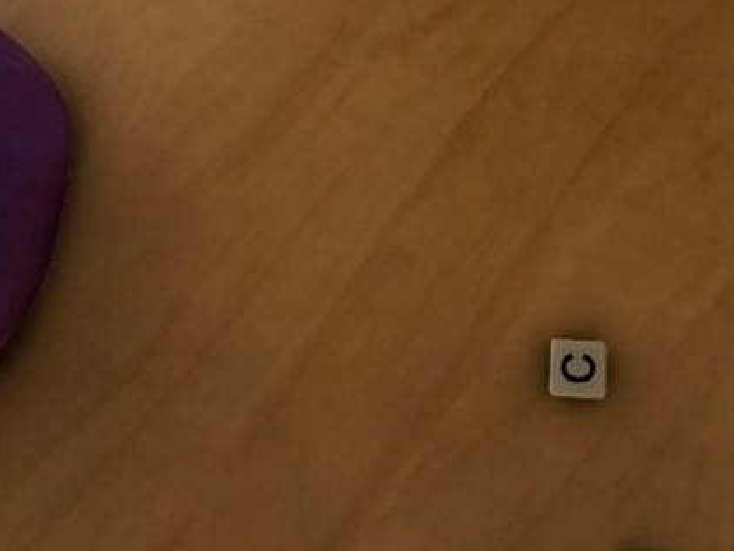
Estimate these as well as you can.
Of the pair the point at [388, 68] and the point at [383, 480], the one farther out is the point at [388, 68].
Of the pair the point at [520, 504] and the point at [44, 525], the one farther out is the point at [44, 525].
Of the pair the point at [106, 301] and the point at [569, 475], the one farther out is the point at [106, 301].
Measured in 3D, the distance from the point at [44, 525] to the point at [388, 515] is 12.6 cm.
